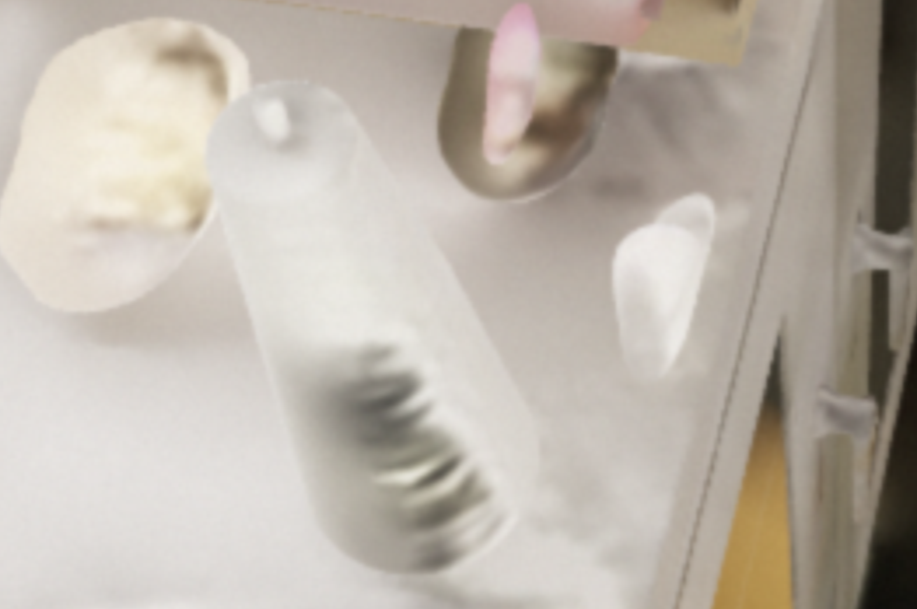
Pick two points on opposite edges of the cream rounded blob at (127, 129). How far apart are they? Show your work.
Real span ≈ 11.0 cm
Edge pixels: (80, 311), (157, 17)
Span in pixels = √((157 - 80)² + (311 - 17)²) = 304 px
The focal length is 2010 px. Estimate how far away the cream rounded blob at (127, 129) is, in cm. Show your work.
Distance = focal length · real span / span in pixels = 2010 · 11.0 / 304 = 72.7 cm
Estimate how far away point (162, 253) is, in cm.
72.1
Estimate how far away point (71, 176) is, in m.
0.720
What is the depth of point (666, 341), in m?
0.681
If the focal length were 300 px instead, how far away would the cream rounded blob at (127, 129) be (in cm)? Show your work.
Distance = focal length · real span / span in pixels = 300 · 11.0 / 304 = 10.9 cm
